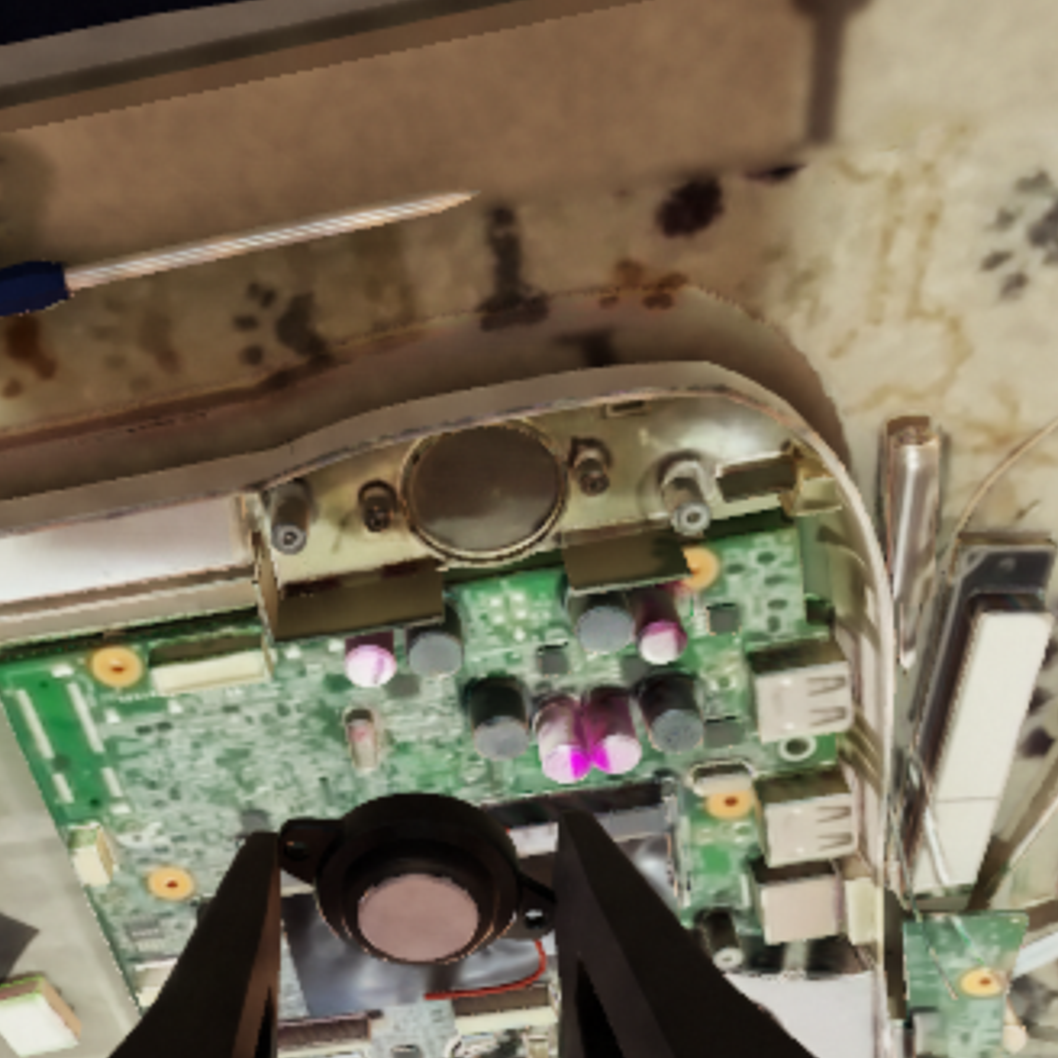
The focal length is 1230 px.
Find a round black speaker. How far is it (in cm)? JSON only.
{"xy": [362, 878], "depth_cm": 12.8}
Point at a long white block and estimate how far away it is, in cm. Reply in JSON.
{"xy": [1004, 614], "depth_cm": 18.4}
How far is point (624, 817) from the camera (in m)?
0.19
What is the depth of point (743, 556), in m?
0.18
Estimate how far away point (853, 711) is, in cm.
19.1
